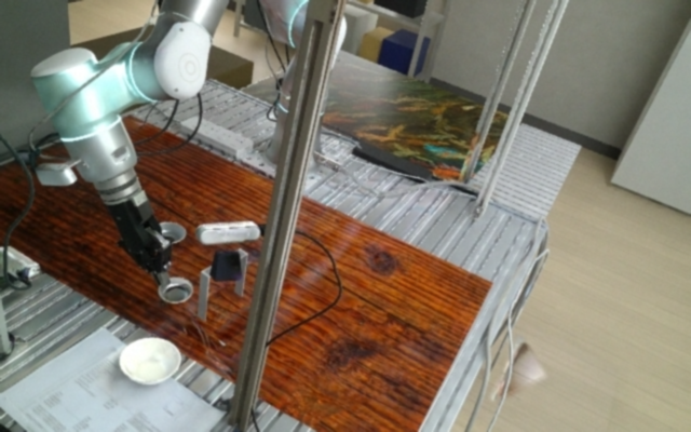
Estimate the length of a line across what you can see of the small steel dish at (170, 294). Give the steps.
True size ≈ 6.6 cm
Opposite edges: (157, 291), (193, 291)
Size in pixels = 193 - 157 = 36 px
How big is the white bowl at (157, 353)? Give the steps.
True size ≈ 9.9 cm
Opposite edges: (120, 361), (180, 361)
Size in pixels = 180 - 120 = 60 px
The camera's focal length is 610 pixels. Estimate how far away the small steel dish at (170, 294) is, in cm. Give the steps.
Distance from the camera = focal length · true size / size in pixels = 610 · 6.6 / 36 = 111.8 cm
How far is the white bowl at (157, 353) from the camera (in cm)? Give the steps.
Distance from the camera = focal length · true size / size in pixels = 610 · 9.9 / 60 = 100.7 cm
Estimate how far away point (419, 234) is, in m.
1.561
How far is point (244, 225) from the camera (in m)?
0.863
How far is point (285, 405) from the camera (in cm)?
105.8
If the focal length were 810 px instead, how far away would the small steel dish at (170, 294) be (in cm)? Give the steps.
Distance from the camera = focal length · true size / size in pixels = 810 · 6.6 / 36 = 148.5 cm
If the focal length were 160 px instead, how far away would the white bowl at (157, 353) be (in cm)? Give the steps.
Distance from the camera = focal length · true size / size in pixels = 160 · 9.9 / 60 = 26.4 cm
